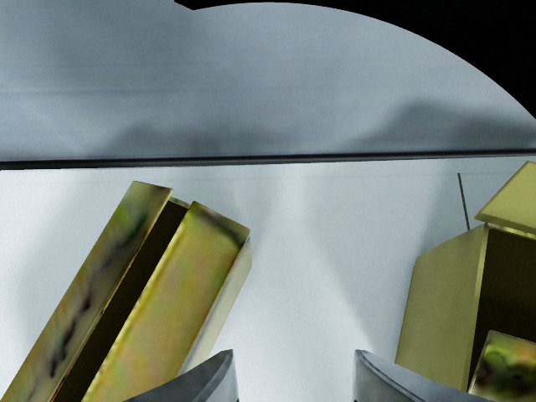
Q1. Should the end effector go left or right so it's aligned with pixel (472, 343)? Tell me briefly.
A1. Confirmed: right.

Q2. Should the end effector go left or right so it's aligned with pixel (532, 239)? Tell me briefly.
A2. Confirmed: right.

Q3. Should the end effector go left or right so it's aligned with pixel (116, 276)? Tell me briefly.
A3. Confirmed: left.

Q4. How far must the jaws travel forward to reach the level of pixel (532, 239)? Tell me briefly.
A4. Close to 0.13 meters.

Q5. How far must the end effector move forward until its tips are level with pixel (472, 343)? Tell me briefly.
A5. Roughly 0.10 meters ahead of the tips.

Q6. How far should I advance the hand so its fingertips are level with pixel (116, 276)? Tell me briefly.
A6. 0.10 meters along the approach axis.

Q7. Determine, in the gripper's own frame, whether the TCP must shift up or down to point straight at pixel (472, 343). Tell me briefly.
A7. You'd move down.

